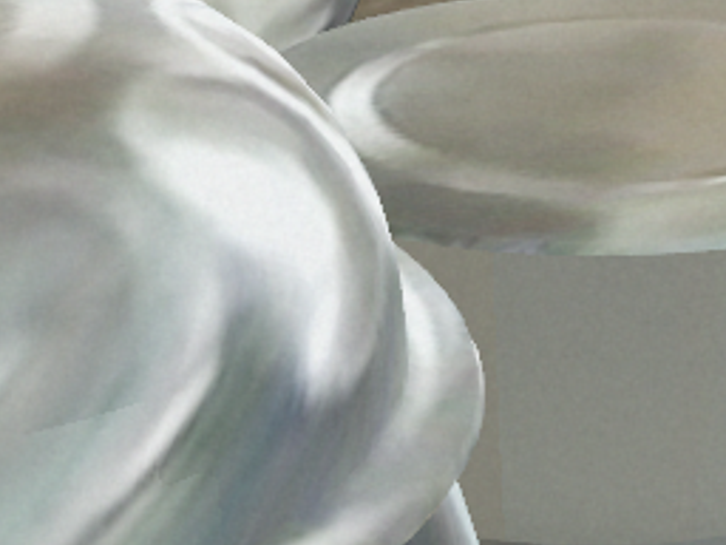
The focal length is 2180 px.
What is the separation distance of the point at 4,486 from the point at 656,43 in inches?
10.09

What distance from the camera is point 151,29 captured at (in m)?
0.27

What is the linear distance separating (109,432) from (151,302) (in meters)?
0.01

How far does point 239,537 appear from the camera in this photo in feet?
0.78

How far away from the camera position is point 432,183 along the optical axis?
379 mm

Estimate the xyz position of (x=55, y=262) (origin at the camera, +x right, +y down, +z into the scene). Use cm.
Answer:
(-3.1, -0.1, 22.5)

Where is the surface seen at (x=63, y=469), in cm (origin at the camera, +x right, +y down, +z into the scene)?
(-3.0, 2.0, 22.1)

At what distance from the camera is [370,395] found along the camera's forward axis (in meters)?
0.26

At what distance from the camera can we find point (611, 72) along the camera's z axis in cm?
43.0

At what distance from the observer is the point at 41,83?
24.7cm

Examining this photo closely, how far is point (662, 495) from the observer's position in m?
0.37

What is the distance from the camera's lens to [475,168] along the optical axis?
15.11 inches

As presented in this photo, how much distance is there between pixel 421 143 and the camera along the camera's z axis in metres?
0.40

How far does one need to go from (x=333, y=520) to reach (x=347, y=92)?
19.2cm

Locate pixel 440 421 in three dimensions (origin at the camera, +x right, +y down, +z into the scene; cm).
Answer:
(1.0, 1.8, 27.0)
